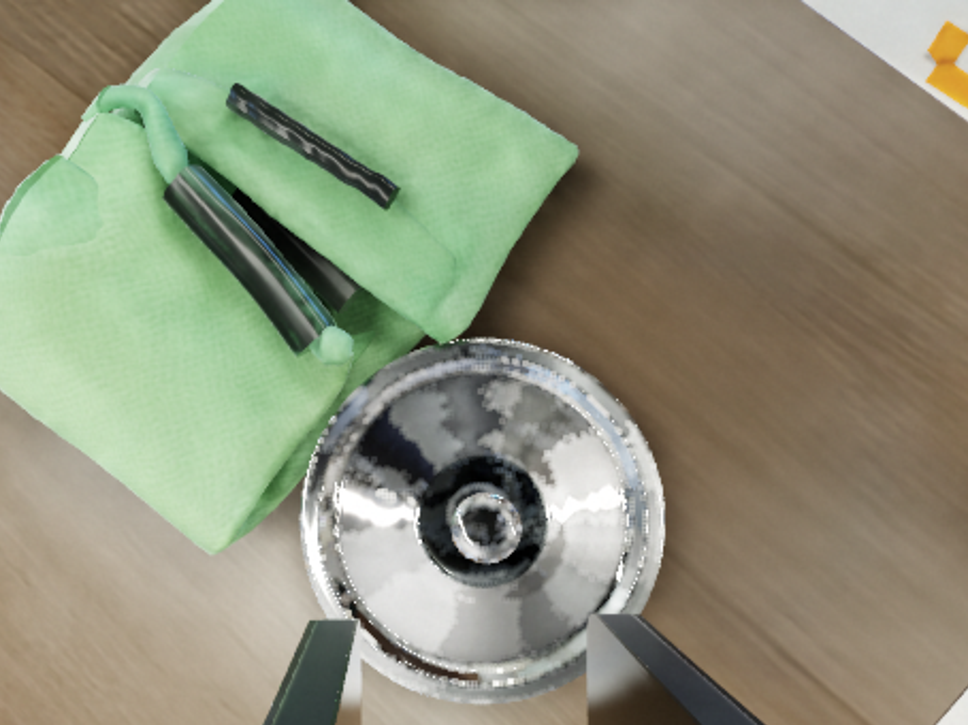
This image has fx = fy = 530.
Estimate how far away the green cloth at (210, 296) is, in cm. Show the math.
Real size ≈ 13.1 cm
Endpoints: (87, 454), (408, 45)
Size in pixels = √((408 - 87)² + (454 - 45)²) = 520 px
Distance = focal length × real size / size in pixels = 530 × 13.1 / 520 = 13.4 cm
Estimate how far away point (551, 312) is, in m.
0.153
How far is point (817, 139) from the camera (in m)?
0.151
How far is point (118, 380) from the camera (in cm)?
12.6
